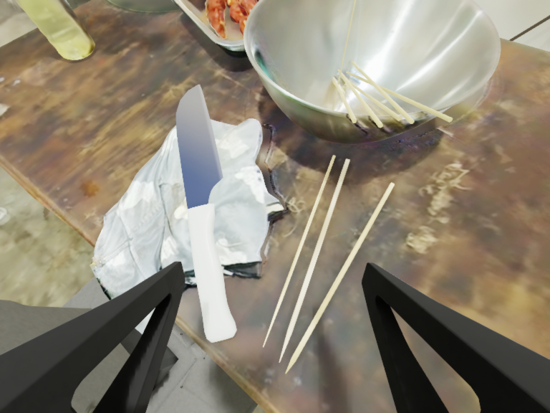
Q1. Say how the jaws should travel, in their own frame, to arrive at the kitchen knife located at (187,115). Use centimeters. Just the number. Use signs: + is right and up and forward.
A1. (-9.4, 5.0, 18.2)

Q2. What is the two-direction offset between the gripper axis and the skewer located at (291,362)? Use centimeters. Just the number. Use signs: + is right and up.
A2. (1.5, -12.2)

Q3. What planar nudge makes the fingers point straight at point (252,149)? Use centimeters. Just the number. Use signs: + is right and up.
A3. (-2.4, 1.8)

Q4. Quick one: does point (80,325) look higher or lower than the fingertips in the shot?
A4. lower

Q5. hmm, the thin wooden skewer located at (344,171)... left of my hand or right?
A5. right

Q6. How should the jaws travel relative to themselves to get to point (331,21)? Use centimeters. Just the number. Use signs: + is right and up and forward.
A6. (7.9, 15.4, 31.2)

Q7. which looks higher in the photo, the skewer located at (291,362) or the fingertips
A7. the fingertips

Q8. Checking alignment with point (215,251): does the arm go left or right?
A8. left

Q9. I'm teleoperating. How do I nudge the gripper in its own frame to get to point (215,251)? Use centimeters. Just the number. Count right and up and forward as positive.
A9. (-5.4, -5.6, 8.2)

